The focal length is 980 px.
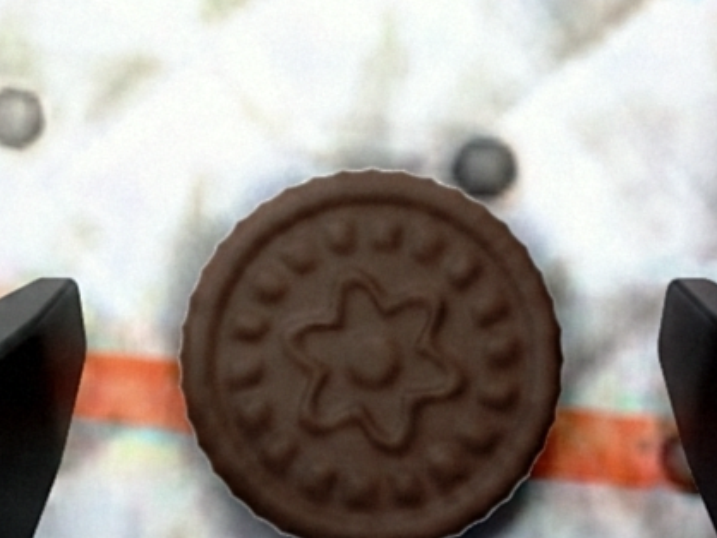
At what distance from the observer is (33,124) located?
0.436ft

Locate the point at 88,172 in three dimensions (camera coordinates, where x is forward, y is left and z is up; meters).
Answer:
(0.132, 0.037, 0.013)

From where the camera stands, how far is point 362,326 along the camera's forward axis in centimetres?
12.0

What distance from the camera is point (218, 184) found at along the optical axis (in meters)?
0.131

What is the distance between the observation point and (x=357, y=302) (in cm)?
12.0

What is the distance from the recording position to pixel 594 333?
13.1 cm

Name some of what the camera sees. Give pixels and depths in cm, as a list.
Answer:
- dark brown round biscuit [323,321]: 11.9 cm

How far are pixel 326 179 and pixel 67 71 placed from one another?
0.134 feet

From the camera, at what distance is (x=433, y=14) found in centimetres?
13.3

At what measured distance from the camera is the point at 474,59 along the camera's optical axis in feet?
0.436

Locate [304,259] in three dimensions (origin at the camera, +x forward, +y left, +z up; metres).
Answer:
(0.120, 0.007, 0.001)

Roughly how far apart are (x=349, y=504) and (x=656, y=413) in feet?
0.142

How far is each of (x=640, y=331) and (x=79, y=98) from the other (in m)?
0.082

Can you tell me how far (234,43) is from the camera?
134mm

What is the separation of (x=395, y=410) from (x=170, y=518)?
3.4cm
